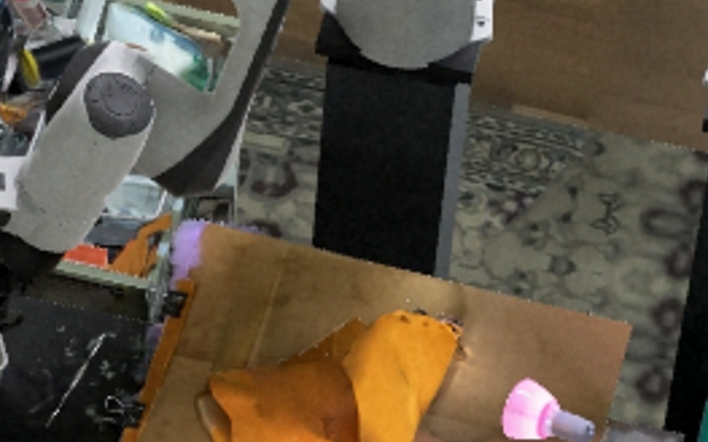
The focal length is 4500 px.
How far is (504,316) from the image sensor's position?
4536 mm

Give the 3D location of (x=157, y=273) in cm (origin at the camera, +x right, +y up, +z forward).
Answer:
(-20.6, -5.5, 474.3)

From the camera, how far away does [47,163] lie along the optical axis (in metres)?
4.216

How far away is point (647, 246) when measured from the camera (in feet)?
18.607

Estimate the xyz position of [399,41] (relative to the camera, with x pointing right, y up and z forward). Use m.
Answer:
(0.048, 0.189, 4.750)

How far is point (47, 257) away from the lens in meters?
4.296

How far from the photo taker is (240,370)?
4447 mm

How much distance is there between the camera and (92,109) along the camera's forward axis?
13.702ft

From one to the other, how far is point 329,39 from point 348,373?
52.3 centimetres

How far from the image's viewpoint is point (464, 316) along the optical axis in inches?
178.45

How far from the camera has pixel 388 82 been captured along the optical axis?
15.709 ft
